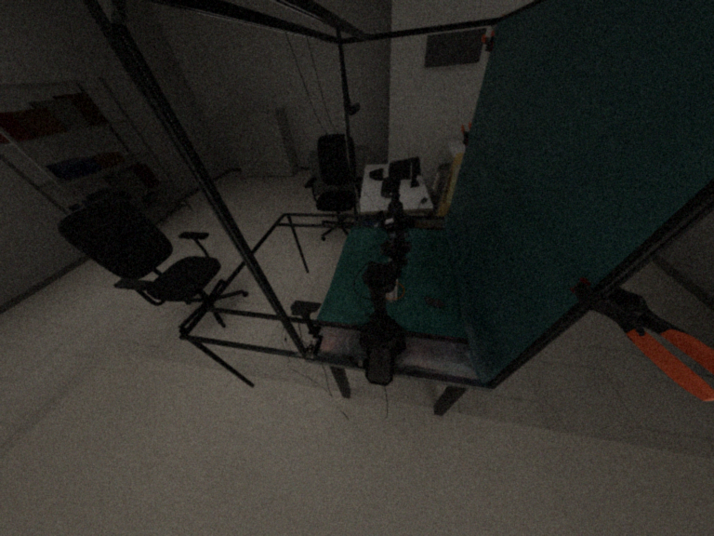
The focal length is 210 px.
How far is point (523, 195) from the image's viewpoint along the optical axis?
63.9 centimetres

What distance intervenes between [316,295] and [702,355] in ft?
6.75

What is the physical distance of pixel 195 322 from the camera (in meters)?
1.09

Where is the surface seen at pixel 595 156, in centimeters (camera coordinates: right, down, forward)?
(47.0, -21.9, 40.8)

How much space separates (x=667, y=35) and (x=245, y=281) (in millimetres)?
2721

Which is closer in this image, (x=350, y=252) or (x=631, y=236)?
(x=631, y=236)

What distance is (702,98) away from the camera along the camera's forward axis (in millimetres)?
266

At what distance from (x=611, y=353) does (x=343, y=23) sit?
2.52 m

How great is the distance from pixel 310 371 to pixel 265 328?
0.62m

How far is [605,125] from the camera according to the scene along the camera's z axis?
39.3 cm

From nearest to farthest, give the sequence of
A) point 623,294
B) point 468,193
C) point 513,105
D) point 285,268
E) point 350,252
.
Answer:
point 623,294, point 513,105, point 468,193, point 350,252, point 285,268

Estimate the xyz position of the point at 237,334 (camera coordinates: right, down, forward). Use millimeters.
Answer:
(-1079, 601, 1873)

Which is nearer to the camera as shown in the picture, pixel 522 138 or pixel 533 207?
pixel 533 207

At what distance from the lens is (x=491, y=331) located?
2.546 ft

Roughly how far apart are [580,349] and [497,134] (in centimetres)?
175.0

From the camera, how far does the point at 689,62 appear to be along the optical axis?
28.1 centimetres

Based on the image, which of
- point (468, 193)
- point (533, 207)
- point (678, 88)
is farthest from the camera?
point (468, 193)

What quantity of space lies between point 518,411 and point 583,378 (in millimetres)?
560

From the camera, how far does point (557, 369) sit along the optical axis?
1.47m

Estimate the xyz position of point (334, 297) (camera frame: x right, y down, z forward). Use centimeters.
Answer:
(-12.7, 16.4, 115.8)

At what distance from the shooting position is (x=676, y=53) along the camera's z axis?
29.6 centimetres

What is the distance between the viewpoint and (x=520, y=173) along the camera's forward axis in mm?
669

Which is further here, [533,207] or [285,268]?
[285,268]
